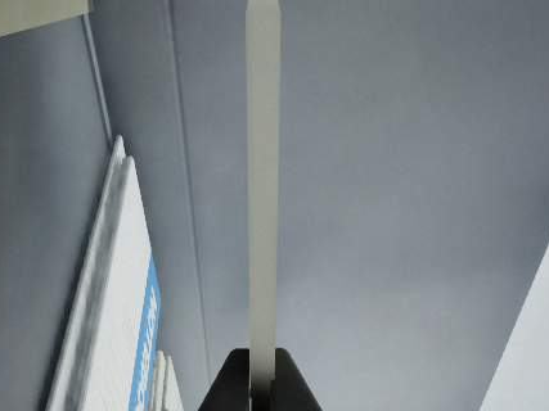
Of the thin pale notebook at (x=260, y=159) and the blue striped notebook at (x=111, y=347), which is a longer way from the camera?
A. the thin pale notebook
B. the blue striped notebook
B
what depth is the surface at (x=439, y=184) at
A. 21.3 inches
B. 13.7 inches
A
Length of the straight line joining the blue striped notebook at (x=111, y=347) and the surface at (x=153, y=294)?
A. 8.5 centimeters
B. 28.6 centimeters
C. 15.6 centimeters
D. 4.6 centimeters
C
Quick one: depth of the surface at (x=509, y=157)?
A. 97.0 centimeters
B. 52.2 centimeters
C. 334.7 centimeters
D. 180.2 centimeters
B
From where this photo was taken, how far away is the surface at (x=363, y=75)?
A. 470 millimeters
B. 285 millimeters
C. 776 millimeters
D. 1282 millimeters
A
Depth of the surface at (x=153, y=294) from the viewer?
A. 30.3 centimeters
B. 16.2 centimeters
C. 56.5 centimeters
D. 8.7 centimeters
C
